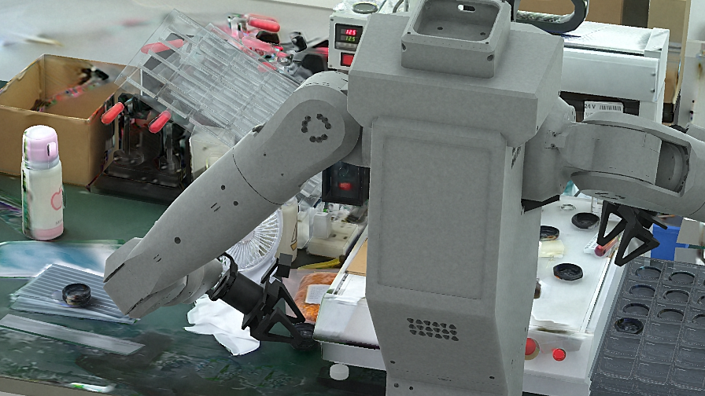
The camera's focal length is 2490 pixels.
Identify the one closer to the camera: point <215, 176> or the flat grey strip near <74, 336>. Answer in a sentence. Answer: Between point <215, 176> and the flat grey strip near <74, 336>, the lens is nearest to point <215, 176>.
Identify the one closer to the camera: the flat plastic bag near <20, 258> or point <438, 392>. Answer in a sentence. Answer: Between the flat plastic bag near <20, 258> and point <438, 392>, the lens is nearest to point <438, 392>.
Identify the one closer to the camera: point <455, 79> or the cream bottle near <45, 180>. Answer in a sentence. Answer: Between point <455, 79> and the cream bottle near <45, 180>, the lens is nearest to point <455, 79>.
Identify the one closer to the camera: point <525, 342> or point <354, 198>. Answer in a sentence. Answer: Between point <525, 342> and point <354, 198>, the lens is nearest to point <525, 342>.
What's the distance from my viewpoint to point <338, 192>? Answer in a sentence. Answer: Point <338, 192> has a depth from the camera of 4.56 m.
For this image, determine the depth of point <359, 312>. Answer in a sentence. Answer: Relative to the camera, point <359, 312> sits at a depth of 4.18 m.
